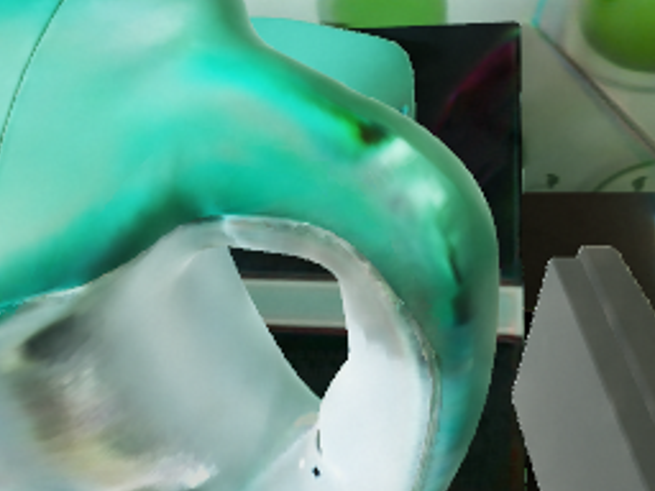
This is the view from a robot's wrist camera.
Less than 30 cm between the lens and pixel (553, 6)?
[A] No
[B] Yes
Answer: A
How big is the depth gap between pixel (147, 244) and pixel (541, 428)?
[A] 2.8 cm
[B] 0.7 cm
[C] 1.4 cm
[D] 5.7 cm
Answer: A
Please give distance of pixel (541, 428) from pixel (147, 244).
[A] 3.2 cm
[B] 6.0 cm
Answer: B
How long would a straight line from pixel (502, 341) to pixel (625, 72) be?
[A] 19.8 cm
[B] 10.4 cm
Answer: A
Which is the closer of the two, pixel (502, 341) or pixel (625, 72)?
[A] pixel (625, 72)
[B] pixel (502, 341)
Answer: B
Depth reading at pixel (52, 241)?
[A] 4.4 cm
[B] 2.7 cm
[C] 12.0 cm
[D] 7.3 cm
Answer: C
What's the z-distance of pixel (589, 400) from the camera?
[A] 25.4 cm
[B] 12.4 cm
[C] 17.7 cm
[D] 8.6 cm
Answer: D
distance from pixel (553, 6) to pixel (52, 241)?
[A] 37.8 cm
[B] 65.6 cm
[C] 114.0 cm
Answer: A
